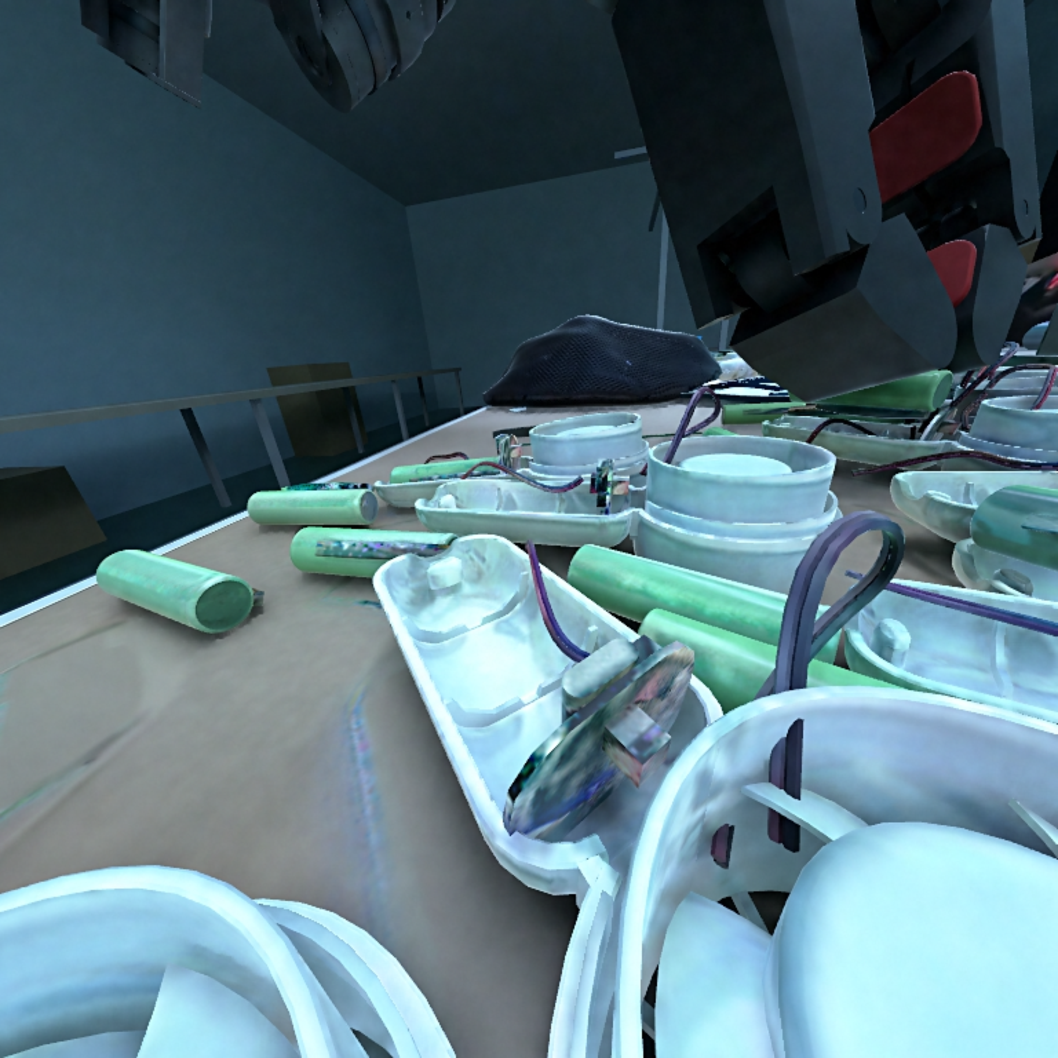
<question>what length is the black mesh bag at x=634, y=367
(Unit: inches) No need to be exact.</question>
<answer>9 inches</answer>
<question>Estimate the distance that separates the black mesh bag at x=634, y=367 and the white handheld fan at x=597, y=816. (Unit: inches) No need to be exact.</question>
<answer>16 inches</answer>
